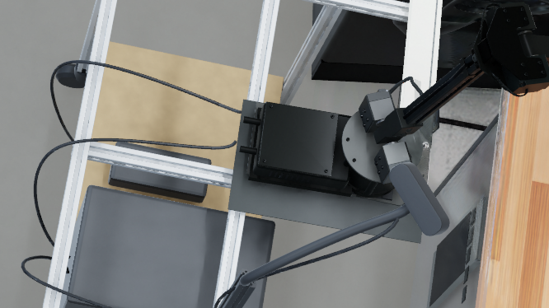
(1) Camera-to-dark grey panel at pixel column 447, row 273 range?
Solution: 320 cm
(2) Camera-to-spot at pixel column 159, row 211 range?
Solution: 296 cm
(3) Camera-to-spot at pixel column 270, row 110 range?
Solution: 289 cm
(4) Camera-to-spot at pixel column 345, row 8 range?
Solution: 306 cm
